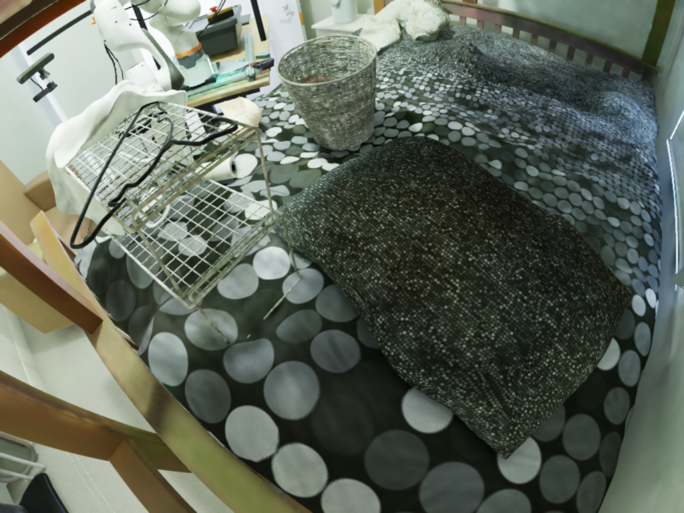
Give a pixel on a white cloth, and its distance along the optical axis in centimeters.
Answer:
[95, 124], 53.8 centimeters

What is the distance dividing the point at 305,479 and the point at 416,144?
723 millimetres

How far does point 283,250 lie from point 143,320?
1.306ft

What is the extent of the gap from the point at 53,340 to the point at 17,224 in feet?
2.47

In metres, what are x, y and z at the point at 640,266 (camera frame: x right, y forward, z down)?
(0.748, 0.654, 0.024)

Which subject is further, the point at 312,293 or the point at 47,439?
the point at 312,293

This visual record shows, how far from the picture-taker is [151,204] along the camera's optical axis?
1.00m

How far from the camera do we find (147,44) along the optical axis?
846mm

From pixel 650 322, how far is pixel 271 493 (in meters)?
0.84

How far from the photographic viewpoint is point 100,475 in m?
1.16

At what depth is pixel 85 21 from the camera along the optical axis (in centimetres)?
142.5

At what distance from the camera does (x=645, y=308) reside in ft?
1.90

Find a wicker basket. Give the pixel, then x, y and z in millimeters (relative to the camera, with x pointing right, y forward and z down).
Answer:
(340, 133), at (-3, 950, -347)

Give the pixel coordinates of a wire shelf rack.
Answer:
(219, 278)

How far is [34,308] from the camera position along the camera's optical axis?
4.449 ft

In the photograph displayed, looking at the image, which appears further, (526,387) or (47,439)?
(526,387)

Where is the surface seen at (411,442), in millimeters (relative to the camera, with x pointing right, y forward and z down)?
(112, 501, 299)

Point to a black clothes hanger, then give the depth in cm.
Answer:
(172, 141), 49.8 cm

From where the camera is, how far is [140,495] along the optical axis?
30.8 cm

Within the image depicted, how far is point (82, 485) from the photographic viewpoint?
3.670 ft

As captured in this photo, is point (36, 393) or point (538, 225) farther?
point (538, 225)

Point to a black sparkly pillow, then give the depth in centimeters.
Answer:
(495, 294), 50.6 centimeters
